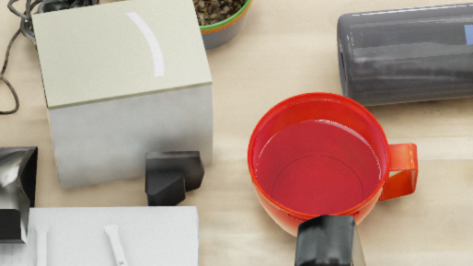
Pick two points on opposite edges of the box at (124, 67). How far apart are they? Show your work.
Real span ≈ 18.5 cm
Edge pixels: (113, 2), (143, 176)
Span in the image = sqrt((143 - 113)^2 + (176 - 2)^2) = 177 px
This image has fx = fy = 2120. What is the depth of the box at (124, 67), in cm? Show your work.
Depth = focal length * real span / span in the image = 2120 * 18.5 / 177 = 221.6 cm
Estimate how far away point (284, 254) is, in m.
2.065
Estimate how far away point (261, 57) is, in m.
2.205
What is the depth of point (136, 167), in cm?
210.9
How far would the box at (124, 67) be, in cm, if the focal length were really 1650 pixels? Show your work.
Depth = focal length * real span / span in the image = 1650 * 18.5 / 177 = 172.5 cm
